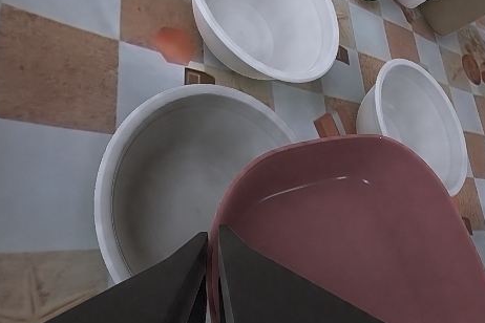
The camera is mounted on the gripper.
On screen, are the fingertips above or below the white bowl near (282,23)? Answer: below
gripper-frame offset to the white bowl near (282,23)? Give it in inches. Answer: right 2.3 inches, up 3.5 inches, forward 8.4 inches
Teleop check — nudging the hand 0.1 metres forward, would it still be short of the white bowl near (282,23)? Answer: yes
